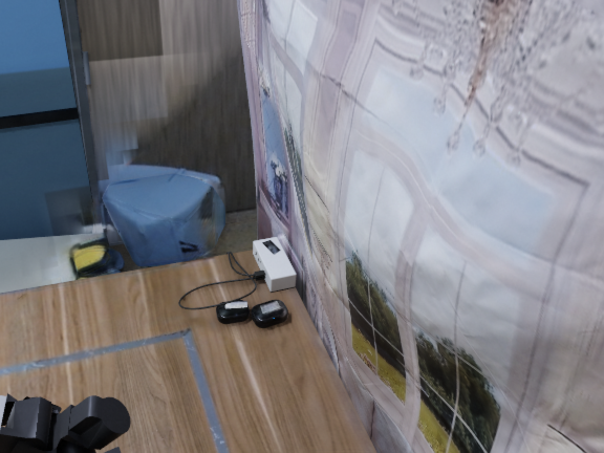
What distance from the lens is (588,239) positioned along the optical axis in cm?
57.1

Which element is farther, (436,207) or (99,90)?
(99,90)

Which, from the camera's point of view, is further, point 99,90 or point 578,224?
point 99,90

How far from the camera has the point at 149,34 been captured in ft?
7.816

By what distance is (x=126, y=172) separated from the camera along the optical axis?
2.692 metres

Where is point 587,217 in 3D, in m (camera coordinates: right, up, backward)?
(0.247, 0.008, -0.567)

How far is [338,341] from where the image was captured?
4.196ft

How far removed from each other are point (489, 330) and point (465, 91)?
267mm

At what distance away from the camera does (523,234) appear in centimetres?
63.4

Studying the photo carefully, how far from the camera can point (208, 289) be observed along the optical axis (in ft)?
4.902

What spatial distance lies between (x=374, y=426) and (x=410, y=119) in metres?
0.618

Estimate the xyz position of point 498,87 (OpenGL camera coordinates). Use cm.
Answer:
(20.0, 14.1, -66.6)

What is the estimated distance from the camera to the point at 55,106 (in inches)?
94.19

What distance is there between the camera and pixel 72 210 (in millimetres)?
2684

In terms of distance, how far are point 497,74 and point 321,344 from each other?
839 mm

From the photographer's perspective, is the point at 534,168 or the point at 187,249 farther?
the point at 187,249

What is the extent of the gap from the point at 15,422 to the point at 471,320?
61.4cm
